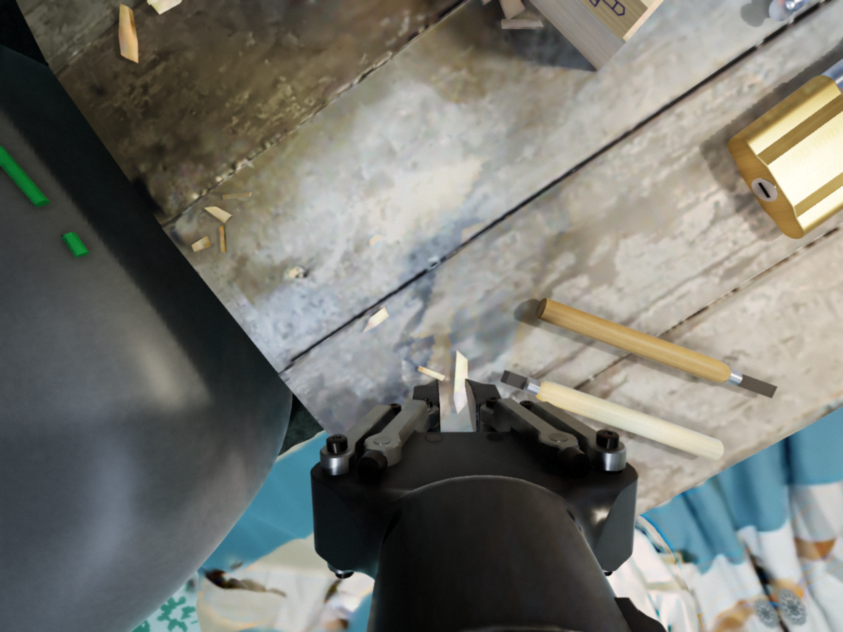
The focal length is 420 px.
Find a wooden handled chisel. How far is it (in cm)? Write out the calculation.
Pixel: (640, 347)
Opposite edges: (537, 307), (774, 392)
Size in the image = √((774 - 537)² + (392 - 307)²) = 252 px
Physical size ≈ 13.9 cm
Depth = focal length × physical size / size in the image = 420 × 13.9 / 252 = 23.2 cm
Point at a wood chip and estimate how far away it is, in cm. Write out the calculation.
Pixel: (458, 385)
Opposite edges: (460, 353), (460, 410)
Size in the image = 410 - 353 = 57 px
Physical size ≈ 3.3 cm
Depth = focal length × physical size / size in the image = 420 × 3.3 / 57 = 24.3 cm
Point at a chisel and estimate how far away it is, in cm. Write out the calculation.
Pixel: (637, 418)
Opposite edges: (502, 375), (723, 452)
Size in the image = √((723 - 502)² + (452 - 375)²) = 234 px
Physical size ≈ 12.7 cm
Depth = focal length × physical size / size in the image = 420 × 12.7 / 234 = 22.8 cm
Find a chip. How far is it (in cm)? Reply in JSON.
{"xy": [506, 5], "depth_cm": 20.6}
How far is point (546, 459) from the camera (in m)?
0.12
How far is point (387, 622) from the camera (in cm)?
6.7
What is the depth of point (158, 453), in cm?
27.7
